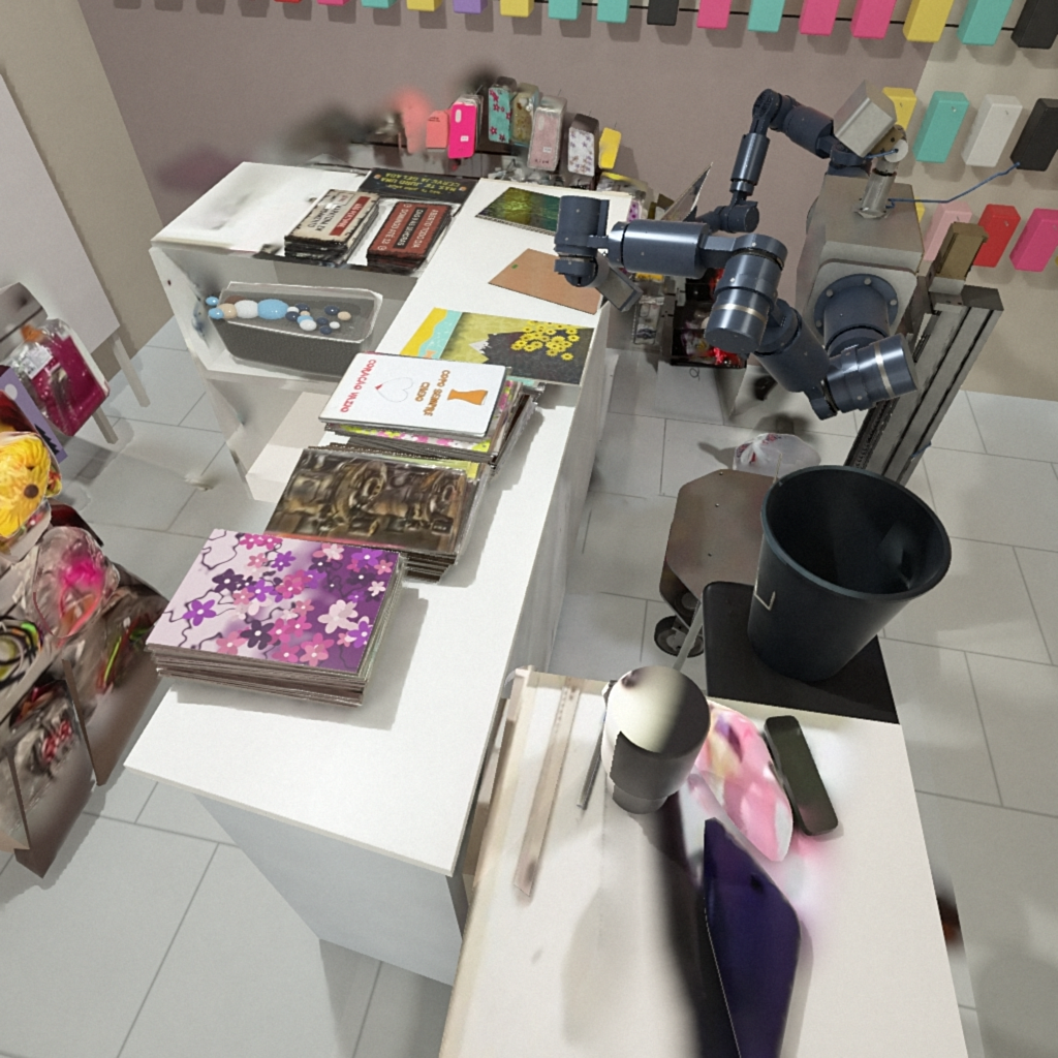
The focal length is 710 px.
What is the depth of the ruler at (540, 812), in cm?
92.7
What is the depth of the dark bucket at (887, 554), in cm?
131.1
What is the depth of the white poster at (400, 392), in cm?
129.9
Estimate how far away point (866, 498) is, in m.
1.295
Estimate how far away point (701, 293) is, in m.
2.998
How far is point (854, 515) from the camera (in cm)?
132.4
